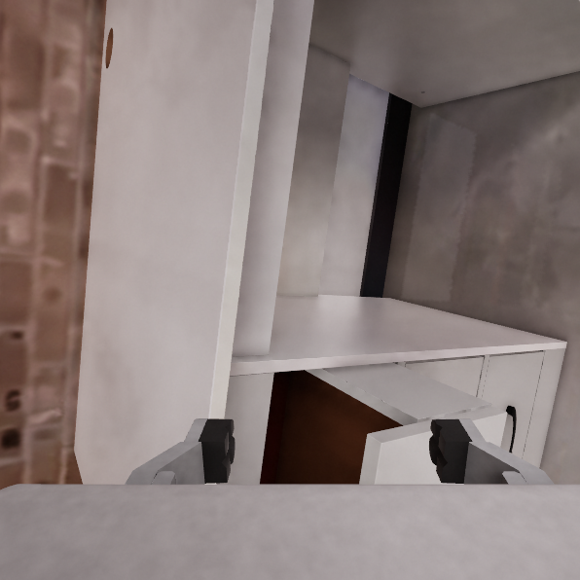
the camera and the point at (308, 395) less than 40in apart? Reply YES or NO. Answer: YES
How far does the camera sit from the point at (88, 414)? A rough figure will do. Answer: That's 73cm.
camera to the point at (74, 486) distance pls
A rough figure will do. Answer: It's 12cm away.
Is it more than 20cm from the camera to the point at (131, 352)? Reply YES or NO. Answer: YES
